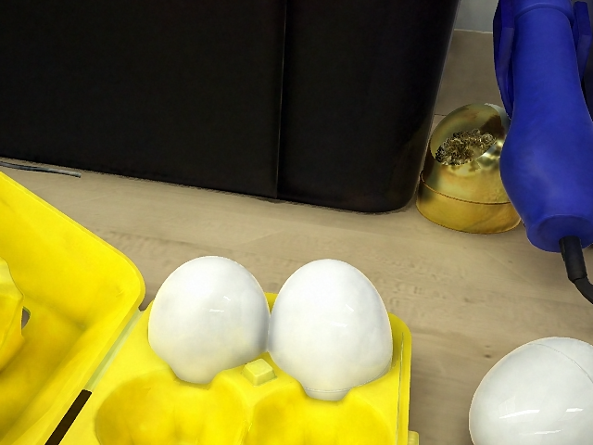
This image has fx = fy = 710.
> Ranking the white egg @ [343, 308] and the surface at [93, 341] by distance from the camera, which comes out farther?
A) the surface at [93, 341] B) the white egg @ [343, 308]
A
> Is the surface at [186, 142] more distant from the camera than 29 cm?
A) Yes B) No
A
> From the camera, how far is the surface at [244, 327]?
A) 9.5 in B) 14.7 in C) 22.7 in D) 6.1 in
A
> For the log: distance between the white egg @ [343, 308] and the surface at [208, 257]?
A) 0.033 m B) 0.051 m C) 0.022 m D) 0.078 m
B
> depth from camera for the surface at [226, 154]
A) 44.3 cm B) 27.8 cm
A
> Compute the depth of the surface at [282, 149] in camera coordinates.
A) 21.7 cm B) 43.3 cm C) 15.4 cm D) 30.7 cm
B
